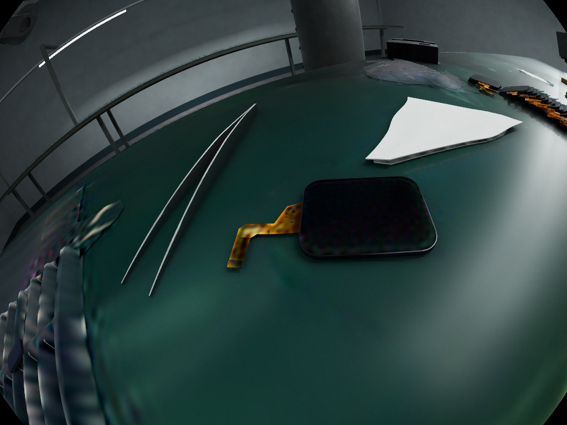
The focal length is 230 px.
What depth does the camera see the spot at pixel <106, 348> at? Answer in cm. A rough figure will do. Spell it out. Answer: five centimetres
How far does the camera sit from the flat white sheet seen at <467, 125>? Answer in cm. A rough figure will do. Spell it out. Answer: ten centimetres
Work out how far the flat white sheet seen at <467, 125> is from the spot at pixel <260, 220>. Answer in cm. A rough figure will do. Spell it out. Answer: thirteen centimetres
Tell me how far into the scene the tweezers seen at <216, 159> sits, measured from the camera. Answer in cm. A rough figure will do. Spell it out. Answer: eleven centimetres
